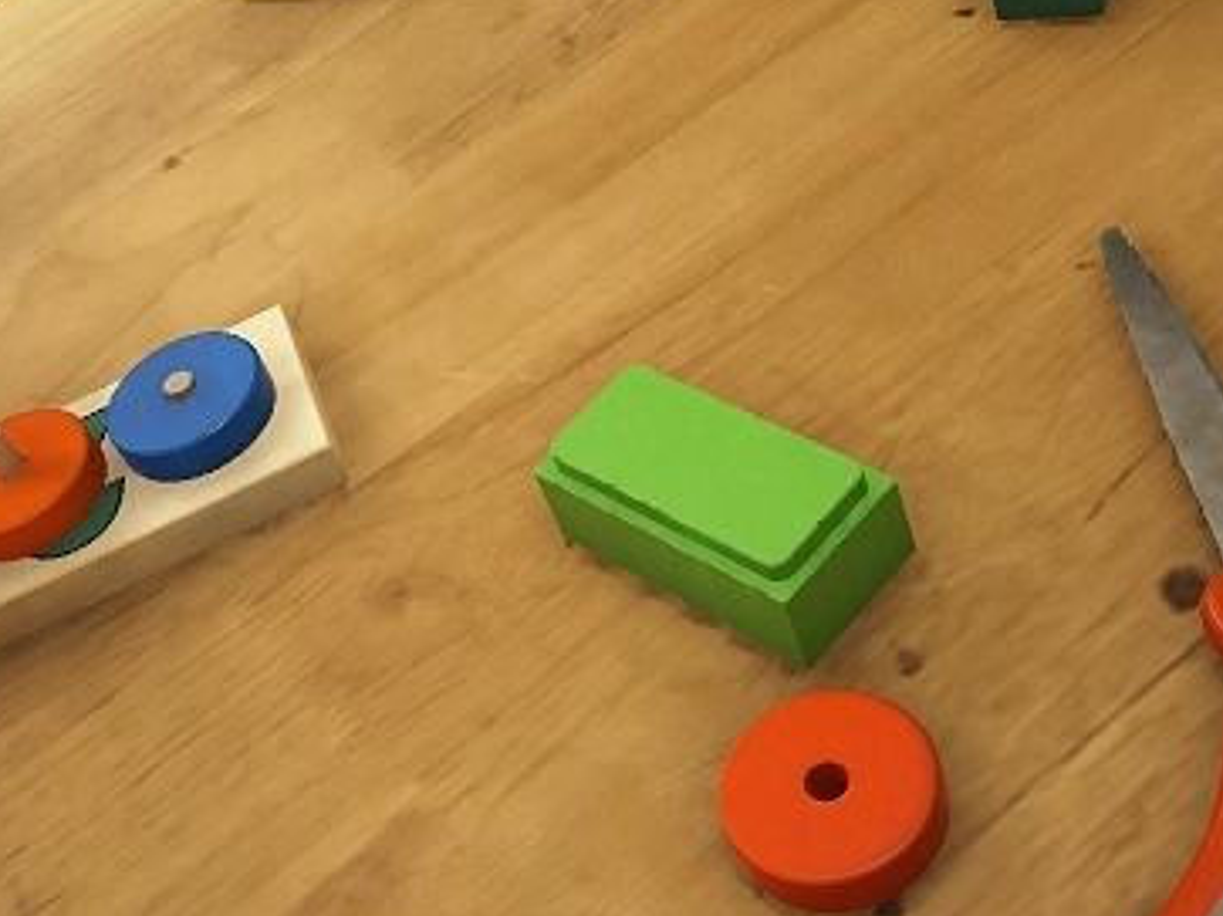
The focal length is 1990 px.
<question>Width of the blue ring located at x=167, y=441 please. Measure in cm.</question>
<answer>3.6</answer>
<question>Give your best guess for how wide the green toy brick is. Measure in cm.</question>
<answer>3.8</answer>
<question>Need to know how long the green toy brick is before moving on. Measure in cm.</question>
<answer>6.6</answer>
